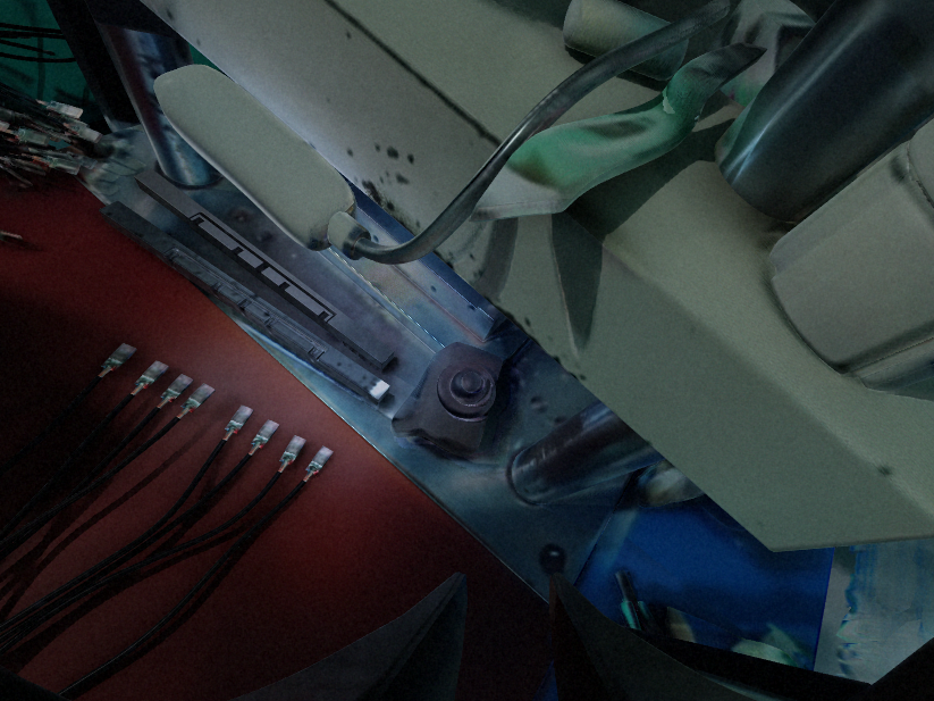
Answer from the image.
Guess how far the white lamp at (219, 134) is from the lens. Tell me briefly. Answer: 13.6 centimeters.
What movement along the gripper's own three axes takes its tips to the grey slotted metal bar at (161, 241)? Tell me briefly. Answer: 23.5 centimeters left, 5.1 centimeters up and 21.0 centimeters forward.
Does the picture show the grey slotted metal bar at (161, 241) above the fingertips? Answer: Yes.
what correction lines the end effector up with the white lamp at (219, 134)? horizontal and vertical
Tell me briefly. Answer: Just 9.4 centimeters left and 11.1 centimeters up.
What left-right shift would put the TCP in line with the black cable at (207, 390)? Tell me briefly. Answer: 18.7 centimeters left.
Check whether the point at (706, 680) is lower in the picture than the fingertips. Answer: Yes.
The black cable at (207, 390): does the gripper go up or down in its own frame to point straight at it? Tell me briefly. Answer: You'd move down.
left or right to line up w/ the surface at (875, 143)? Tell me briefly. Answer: Going by the photo, right.
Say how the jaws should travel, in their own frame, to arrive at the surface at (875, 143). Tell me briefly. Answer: Shift 9.7 centimeters right, 10.8 centimeters up and 4.8 centimeters forward.
